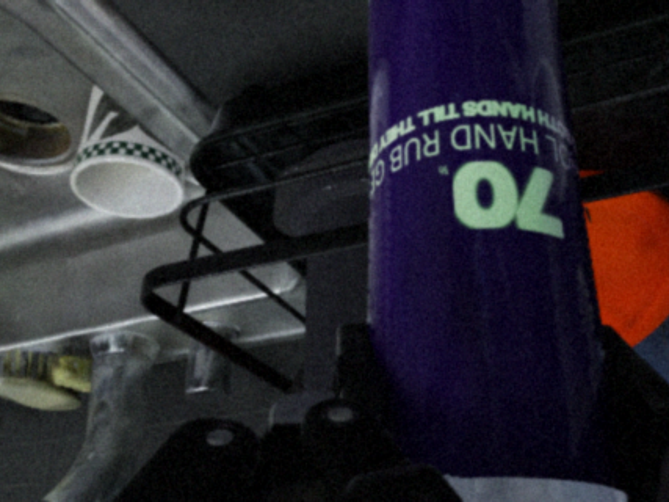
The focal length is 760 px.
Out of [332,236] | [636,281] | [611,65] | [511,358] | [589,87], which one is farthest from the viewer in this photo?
[636,281]

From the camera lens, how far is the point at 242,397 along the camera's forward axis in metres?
0.793

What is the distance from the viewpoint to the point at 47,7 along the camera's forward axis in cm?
34.5

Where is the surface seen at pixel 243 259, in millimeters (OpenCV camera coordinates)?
(-37, 3, 304)

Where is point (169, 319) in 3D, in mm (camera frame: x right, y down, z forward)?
(-77, 32, 353)

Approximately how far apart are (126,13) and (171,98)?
0.184 feet

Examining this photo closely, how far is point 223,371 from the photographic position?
662mm

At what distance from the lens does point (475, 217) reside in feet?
0.465

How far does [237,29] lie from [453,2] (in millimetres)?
213

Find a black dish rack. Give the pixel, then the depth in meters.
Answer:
[304,245], 0.295 meters

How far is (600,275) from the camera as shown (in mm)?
422

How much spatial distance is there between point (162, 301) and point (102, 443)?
352 millimetres

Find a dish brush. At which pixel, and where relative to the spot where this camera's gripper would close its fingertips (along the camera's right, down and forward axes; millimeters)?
[13,385], offset (-340, 106, 563)

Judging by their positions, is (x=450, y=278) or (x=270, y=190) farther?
(x=270, y=190)

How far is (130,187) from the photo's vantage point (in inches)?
23.58

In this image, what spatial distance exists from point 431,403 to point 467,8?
8.7 cm

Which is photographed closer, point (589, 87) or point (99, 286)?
point (589, 87)

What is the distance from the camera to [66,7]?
0.340m

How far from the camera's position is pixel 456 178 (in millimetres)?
147
